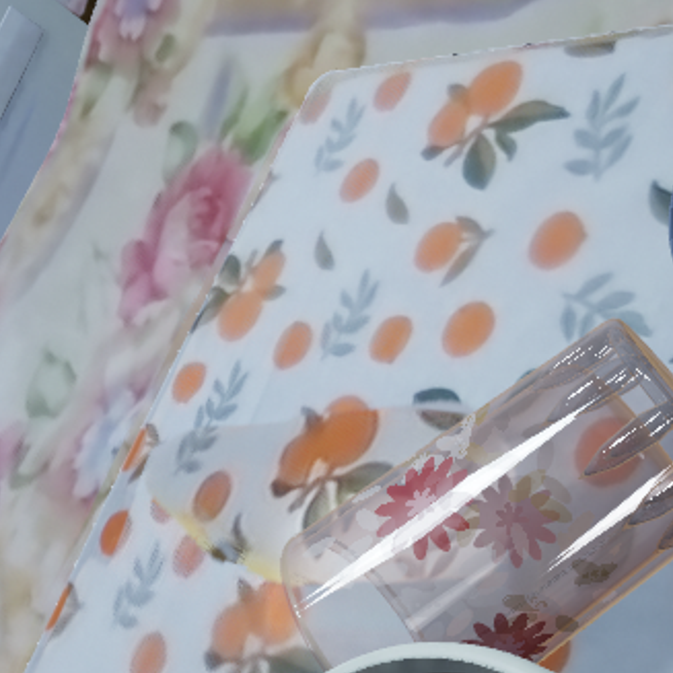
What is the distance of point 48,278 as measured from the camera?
127.4 centimetres

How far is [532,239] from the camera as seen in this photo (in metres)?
0.37

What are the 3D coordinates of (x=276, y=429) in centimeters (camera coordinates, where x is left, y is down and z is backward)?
(2.3, 3.5, -41.5)

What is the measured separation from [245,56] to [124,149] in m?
0.21

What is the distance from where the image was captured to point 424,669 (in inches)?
6.02

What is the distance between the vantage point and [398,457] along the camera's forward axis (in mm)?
364

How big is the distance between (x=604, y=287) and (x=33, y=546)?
0.81m

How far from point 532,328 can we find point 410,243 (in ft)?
0.25

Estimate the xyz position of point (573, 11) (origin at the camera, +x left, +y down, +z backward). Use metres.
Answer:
(-0.176, -0.242, -0.835)

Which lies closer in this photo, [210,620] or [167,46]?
[210,620]

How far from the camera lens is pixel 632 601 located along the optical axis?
284 millimetres

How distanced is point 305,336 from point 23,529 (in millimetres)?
714

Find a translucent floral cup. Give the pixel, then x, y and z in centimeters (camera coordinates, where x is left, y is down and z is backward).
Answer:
(601, 501), at (-5.9, 3.7, -24.8)

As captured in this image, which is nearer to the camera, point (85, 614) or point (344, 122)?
point (85, 614)

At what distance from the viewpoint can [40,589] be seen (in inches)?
38.54

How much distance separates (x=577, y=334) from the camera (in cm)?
33.7

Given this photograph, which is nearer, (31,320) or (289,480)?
(289,480)

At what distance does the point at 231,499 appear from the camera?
1.360 ft
